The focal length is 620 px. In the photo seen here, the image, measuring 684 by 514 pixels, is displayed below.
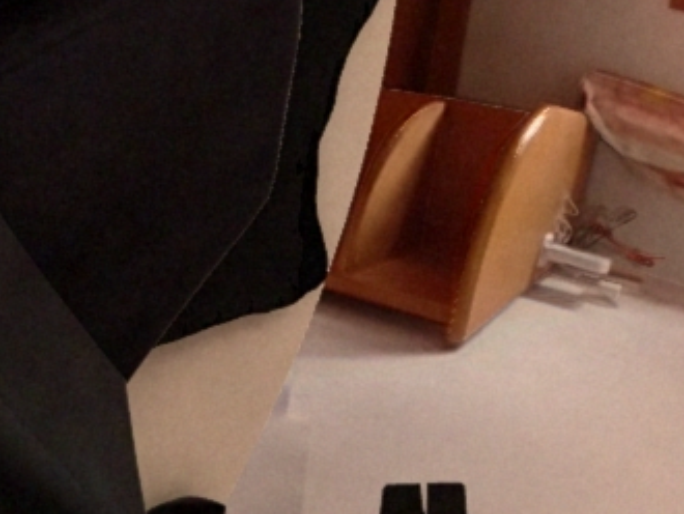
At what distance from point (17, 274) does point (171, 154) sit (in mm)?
83

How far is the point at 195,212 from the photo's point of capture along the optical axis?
0.264 metres

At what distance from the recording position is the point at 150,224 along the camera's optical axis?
243mm

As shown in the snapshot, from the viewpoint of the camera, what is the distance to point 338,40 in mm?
365

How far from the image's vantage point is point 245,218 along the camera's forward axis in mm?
294

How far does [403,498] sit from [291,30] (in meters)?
0.235

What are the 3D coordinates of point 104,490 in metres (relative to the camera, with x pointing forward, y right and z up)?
(0.180, -0.078, -0.070)

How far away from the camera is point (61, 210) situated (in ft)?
0.671

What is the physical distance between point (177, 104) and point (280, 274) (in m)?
0.158

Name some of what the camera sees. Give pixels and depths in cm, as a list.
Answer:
- folded black shirt (117, 133): 21.7 cm

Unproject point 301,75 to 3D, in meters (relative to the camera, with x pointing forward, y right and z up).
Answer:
(0.344, -0.025, 0.102)

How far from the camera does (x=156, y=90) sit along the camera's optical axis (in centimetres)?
22.8

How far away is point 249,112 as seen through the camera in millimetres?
277

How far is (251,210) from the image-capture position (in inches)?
11.66

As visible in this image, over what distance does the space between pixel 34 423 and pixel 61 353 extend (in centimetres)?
4.2
